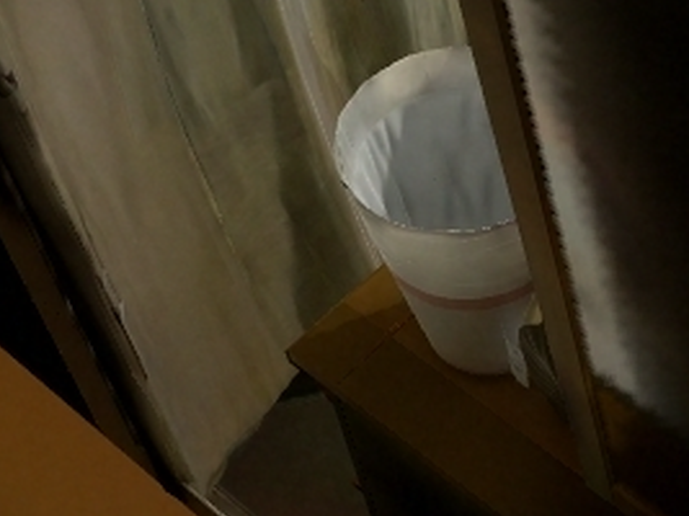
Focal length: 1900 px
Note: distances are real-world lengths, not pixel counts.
The spot at (429, 429) to the spot at (228, 279), how far? Roughly is fine.
Answer: about 0.8 meters
depth from camera for the spot at (463, 478)
Roughly is fine.
Answer: about 2.1 meters
Depth reading at the spot at (3, 1)? Roughly is fine.
Answer: about 2.3 meters
distance camera the spot at (429, 429)
Roughly is fine.
Answer: about 2.1 meters
How far into the scene is the spot at (548, 78), counting from the camera? Roughly is fine.
Answer: about 1.4 meters
